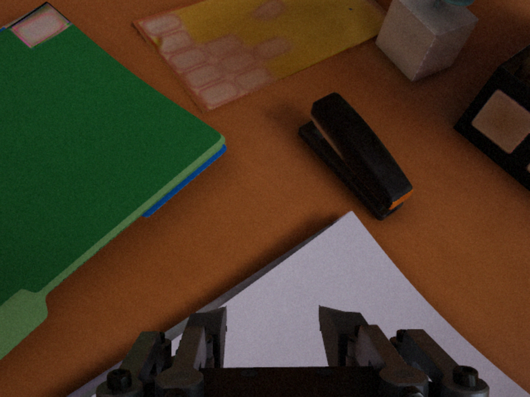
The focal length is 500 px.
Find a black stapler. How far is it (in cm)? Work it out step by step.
Position in the image: (339, 137)
Endpoints: (311, 106), (402, 204)
Size in the image = √((402 − 311)² + (204 − 106)²) = 134 px
Actual size ≈ 11.9 cm
Depth = focal length × actual size / size in the image = 500 × 11.9 / 134 = 44.4 cm
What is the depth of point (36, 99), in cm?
45.2
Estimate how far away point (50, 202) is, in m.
0.399
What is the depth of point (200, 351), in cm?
14.0
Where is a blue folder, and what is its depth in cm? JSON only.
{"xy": [219, 151], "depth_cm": 44.1}
